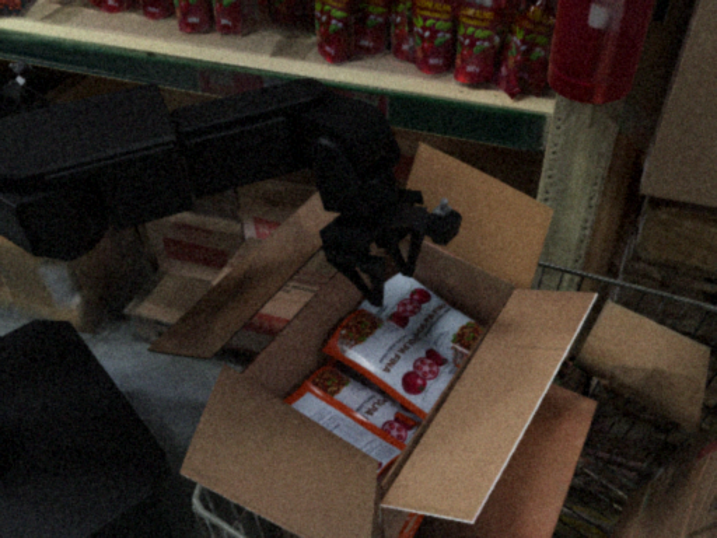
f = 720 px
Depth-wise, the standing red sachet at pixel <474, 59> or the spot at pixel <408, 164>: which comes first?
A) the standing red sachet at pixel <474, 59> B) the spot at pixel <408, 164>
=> A)
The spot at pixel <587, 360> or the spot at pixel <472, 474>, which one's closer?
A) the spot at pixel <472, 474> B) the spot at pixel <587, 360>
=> A)
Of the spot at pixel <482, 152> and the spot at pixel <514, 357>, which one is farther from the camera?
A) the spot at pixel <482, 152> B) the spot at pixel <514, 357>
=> A)
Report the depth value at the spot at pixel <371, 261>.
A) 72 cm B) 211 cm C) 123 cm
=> A)
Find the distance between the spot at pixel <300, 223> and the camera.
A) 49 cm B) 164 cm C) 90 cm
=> C)
